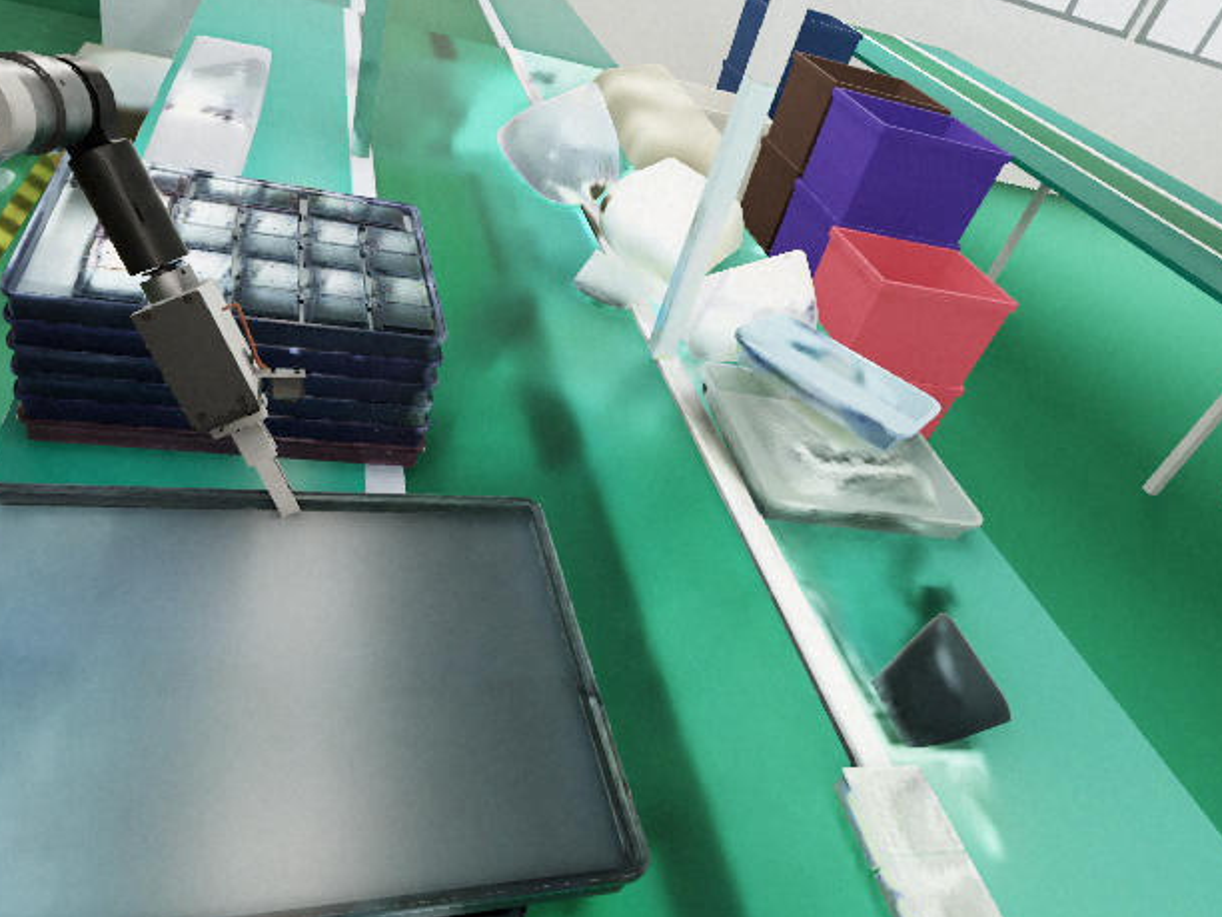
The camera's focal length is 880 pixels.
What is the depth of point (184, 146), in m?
1.48
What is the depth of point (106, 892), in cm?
44.2
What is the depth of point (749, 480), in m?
1.15
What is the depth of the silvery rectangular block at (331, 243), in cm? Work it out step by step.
Physical size ≈ 6.7 cm
Edges: (303, 243), (363, 245)
Size in the image = √((363 − 303)² + (245 − 243)²) = 60 px
Depth = focal length × physical size ÷ size in the image = 880 × 6.7 ÷ 60 = 98.3 cm
